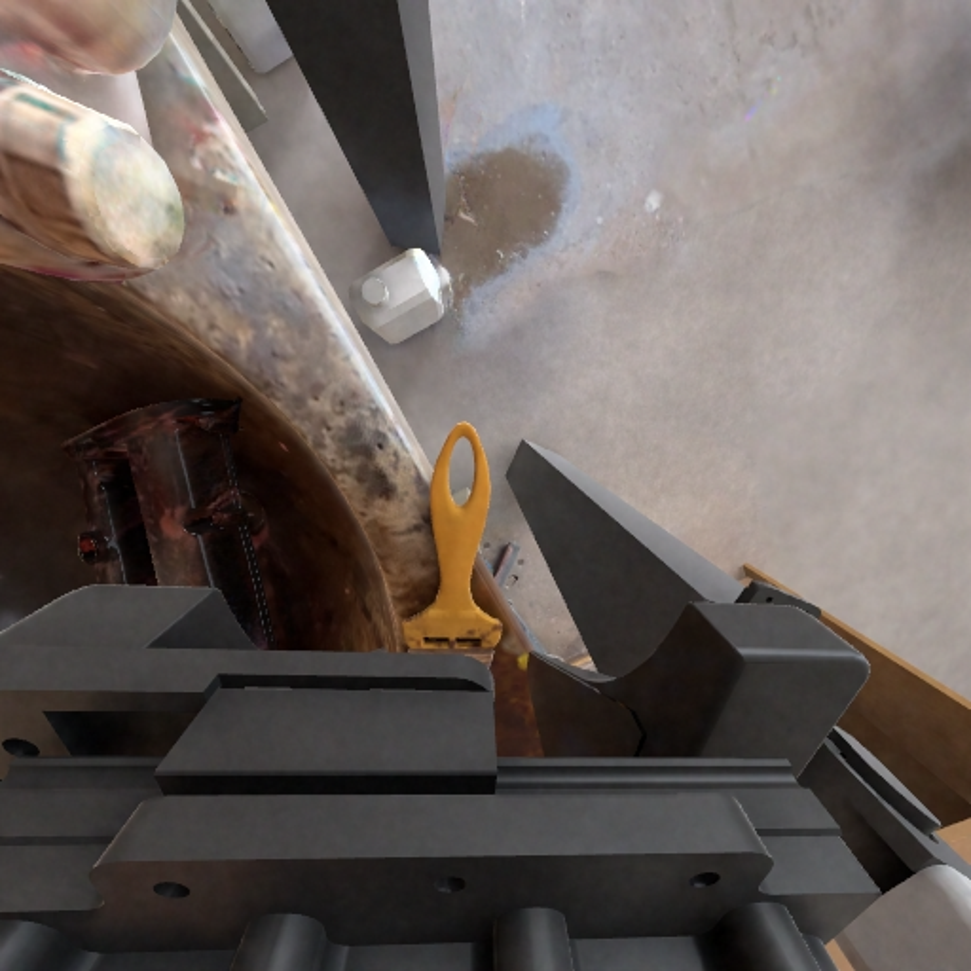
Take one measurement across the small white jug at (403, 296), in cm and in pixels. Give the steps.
Real span ≈ 19.5 cm
Edges: (361, 320), (437, 277)
Apparent span = sqrt((437 - 361)^2 + (320 - 277)^2) = 87 px
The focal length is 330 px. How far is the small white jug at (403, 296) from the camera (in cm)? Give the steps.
Distance from the camera = focal length * real span / apparent span = 330 * 19.5 / 87 = 74.0 cm
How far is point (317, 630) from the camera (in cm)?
48.2
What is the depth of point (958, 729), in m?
0.776
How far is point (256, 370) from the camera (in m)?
0.197
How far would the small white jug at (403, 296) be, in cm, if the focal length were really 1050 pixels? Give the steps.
Distance from the camera = focal length * real span / apparent span = 1050 * 19.5 / 87 = 235.3 cm
